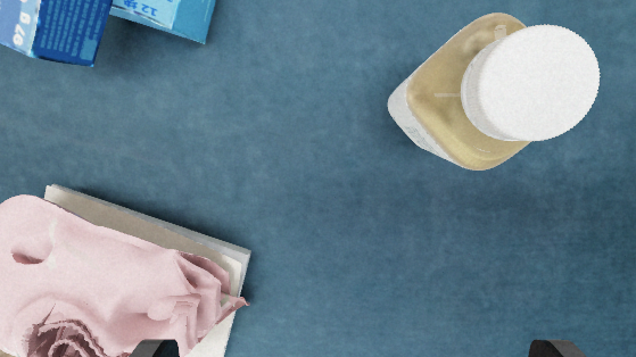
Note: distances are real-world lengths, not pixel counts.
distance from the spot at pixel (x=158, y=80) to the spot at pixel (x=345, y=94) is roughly 6.6 inches
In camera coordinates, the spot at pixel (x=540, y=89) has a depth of 4.0 inches.
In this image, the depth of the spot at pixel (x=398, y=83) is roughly 10.8 inches.
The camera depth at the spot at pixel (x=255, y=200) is 12.1 inches.
